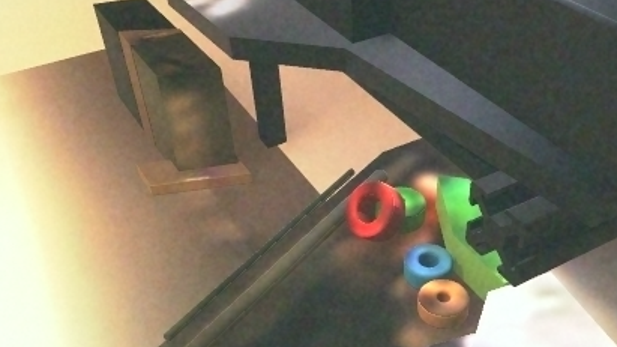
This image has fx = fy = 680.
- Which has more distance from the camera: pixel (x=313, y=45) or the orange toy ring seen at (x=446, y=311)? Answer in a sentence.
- Measured from the camera, the farther of the orange toy ring seen at (x=446, y=311) and pixel (x=313, y=45) is the orange toy ring seen at (x=446, y=311).
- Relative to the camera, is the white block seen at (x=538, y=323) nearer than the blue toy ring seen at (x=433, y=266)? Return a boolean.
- True
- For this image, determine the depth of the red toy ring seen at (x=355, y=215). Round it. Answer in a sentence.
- Measured from the camera, the red toy ring seen at (x=355, y=215) is 42 centimetres away.
